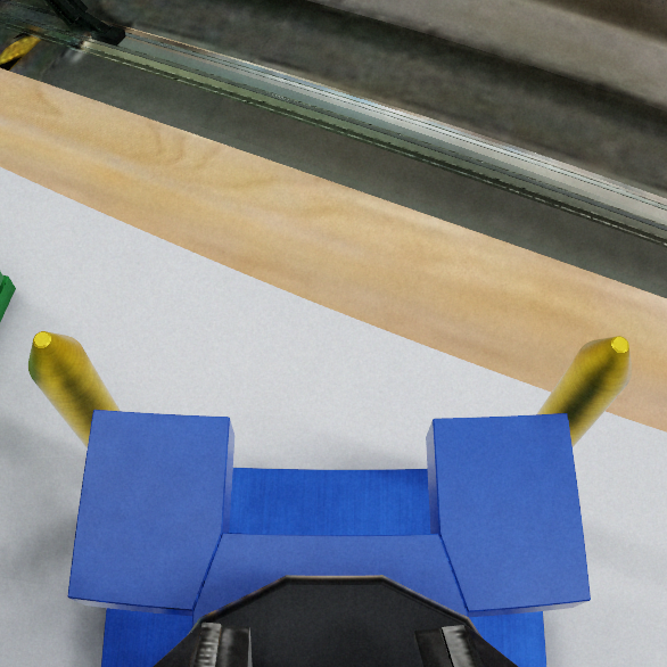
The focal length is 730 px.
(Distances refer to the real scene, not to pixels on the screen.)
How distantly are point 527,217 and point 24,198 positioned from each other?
0.876m

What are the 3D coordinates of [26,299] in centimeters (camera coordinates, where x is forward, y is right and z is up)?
(30.0, -13.3, 1.1)

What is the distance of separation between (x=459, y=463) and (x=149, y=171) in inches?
10.47

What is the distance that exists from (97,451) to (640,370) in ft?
0.818

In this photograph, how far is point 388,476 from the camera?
10.01 inches

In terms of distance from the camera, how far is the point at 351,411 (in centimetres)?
28.1

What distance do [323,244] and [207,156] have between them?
82 millimetres

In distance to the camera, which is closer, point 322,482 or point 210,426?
point 210,426

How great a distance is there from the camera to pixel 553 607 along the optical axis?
145 millimetres

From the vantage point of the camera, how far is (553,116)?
117.8 centimetres

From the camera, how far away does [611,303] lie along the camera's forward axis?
1.090 feet

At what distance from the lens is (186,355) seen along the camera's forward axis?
29.0 centimetres

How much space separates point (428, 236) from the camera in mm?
349

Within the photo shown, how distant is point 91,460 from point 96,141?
0.267m

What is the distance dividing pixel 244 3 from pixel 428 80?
408 millimetres

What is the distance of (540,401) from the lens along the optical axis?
0.930ft

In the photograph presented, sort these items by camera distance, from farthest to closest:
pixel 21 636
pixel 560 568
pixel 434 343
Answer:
pixel 434 343 → pixel 21 636 → pixel 560 568

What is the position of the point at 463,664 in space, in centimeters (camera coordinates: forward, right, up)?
(8.4, 1.6, -4.1)

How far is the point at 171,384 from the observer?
28.4cm

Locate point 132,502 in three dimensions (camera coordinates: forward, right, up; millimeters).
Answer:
(149, -42, -37)

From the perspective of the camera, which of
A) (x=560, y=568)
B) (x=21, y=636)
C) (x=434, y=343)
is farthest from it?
(x=434, y=343)

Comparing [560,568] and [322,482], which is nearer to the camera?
[560,568]
